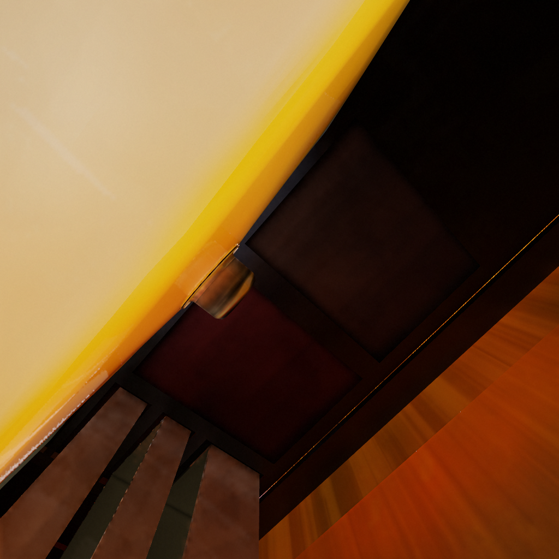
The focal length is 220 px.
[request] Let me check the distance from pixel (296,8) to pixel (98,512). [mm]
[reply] Straight-line distance, pixel (296,8) to pixel (98,512): 1032 mm.
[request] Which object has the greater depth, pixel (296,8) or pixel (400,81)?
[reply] In this photo, of pixel (296,8) and pixel (400,81), the more distant one is pixel (400,81).
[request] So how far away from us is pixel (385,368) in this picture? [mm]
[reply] The estimated depth of pixel (385,368) from the camera is 657 mm.
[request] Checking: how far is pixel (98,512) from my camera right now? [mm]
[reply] The z-distance from the camera to pixel (98,512) is 596 mm.
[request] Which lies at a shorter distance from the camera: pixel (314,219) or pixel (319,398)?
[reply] Comparing pixel (314,219) with pixel (319,398), the nearer to the camera is pixel (314,219).
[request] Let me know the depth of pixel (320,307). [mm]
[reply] The camera is separated from pixel (320,307) by 619 mm.
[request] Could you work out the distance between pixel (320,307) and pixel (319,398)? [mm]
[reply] A straight line from pixel (320,307) to pixel (319,398) would be 295 mm long.
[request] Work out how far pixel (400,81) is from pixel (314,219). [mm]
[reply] Measured in 3D, the distance from pixel (400,81) to pixel (314,219) is 352 mm.
